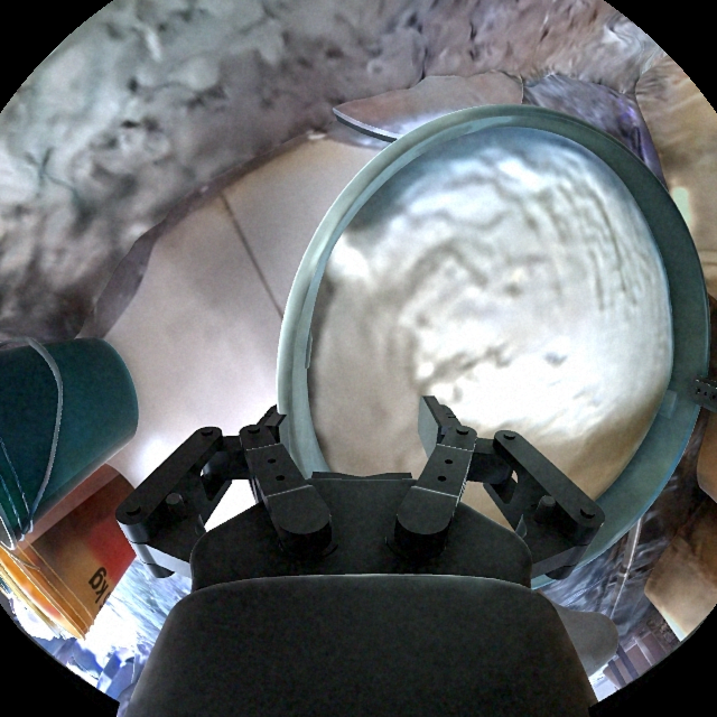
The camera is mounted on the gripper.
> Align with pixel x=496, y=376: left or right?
right
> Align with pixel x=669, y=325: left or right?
right
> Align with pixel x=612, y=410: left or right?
right
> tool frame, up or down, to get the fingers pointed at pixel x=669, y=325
up
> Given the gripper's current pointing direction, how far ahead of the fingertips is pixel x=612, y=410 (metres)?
0.015
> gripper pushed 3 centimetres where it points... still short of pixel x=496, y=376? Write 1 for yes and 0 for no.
0
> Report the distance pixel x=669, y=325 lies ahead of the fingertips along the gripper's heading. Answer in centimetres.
1.3
